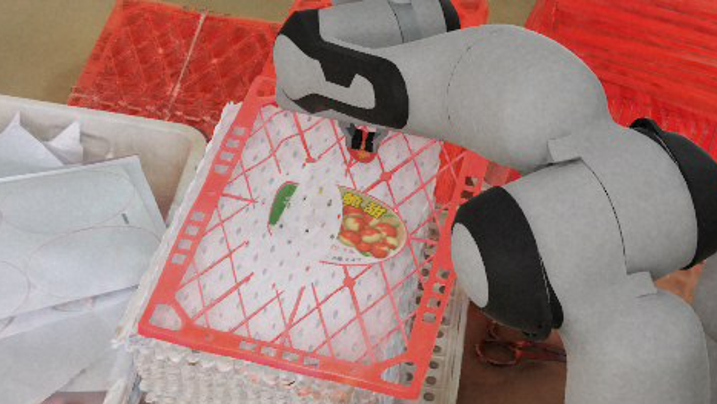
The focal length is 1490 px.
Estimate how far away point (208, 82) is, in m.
2.27
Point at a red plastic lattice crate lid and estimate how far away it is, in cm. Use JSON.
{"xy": [478, 163], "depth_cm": 168.3}
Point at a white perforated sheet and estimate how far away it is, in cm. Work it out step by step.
Pixel: (323, 271)
Opposite edges: (228, 241), (342, 212)
Span in pixels = √((342 − 228)² + (241 − 212)²) = 118 px
Physical span ≈ 13.0 cm
Distance from the camera = focal length × physical span ÷ span in pixels = 1490 × 13.0 ÷ 118 = 164.2 cm
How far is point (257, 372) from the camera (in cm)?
152.5
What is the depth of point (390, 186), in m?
1.66
